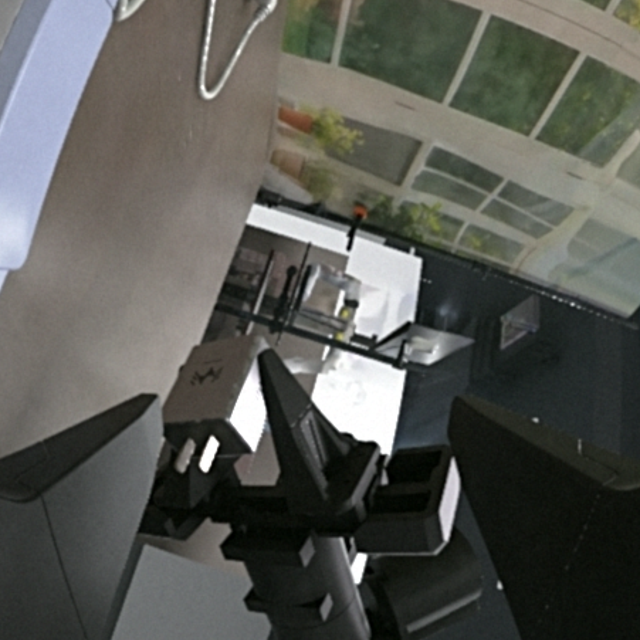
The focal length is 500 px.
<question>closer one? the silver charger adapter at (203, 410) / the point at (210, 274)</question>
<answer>The silver charger adapter at (203, 410) is closer.</answer>
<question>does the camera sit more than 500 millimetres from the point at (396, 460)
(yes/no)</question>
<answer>no</answer>
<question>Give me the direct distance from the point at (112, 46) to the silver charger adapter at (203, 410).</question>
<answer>That's roughly 192 millimetres.</answer>
